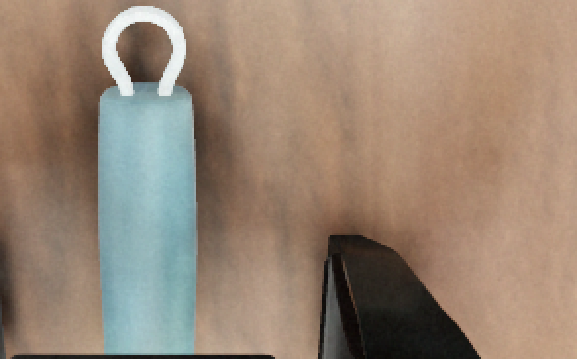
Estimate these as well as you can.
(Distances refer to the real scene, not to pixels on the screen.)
Point (438, 316) is how far from point (222, 12)? No need to be exact. Reply in plain English.
Looks like 2 inches.
Report the depth value at point (222, 12). No need to be exact. Reply in plain English.
It's about 6 inches away.
Estimate the camera's range to the white skimmer at (159, 138). No need to be exact. Reply in plain English.
About 6 inches.
Compute the depth of point (438, 316) in camera coordinates. No need to be exact. Reply in plain English.
About 6 inches.
